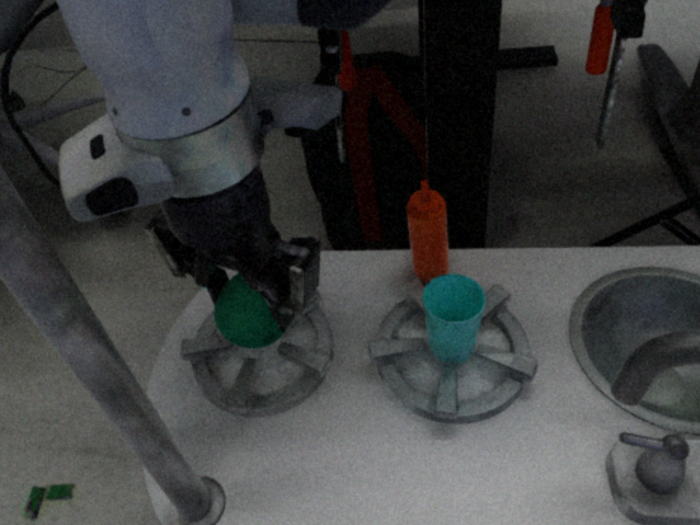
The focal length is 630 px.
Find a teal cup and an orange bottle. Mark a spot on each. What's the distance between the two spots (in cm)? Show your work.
Teal cup: at (460, 315), depth ~ 54.0 cm
Orange bottle: at (435, 243), depth ~ 57.5 cm
Offset in the image plane ~ 6.3 cm
Depth offset = 57.5 - 54.0 = 3.5 cm
Total distance = sqrt(offset in the image plane**2 + depth offset**2) = sqrt(6.3**2 + 3.5**2) = 7.2 cm
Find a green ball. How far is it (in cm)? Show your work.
Pixel: (252, 329)
Edges: (220, 293), (271, 343)
Size in the image = sqrt((271 - 220)**2 + (343 - 293)**2) = 71 px
Real size ~ 6.0 cm
Distance = focal length * real size / size in the image = 630 * 6.0 / 71 = 53.2 cm
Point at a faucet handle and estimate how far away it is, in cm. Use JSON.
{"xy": [668, 464], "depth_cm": 41.5}
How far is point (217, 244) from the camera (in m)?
0.426
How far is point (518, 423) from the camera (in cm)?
49.9
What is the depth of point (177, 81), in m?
0.332
